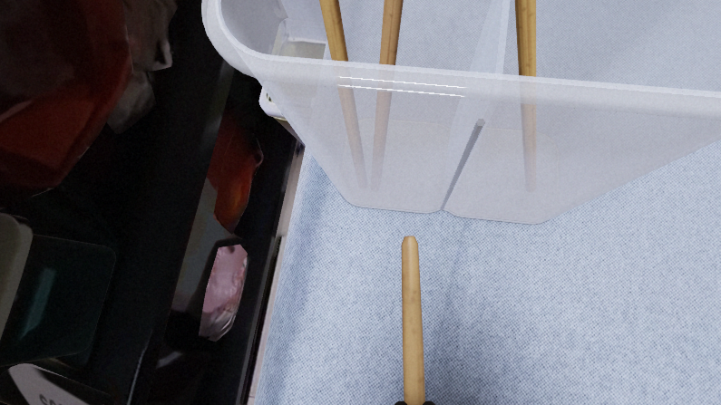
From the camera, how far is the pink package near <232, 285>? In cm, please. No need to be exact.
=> 94 cm
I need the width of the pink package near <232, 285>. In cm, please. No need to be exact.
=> 9 cm
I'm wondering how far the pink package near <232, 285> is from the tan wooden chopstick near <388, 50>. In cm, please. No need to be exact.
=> 92 cm
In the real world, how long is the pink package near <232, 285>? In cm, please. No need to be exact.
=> 25 cm
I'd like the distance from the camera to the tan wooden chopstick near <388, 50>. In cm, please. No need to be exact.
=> 13 cm
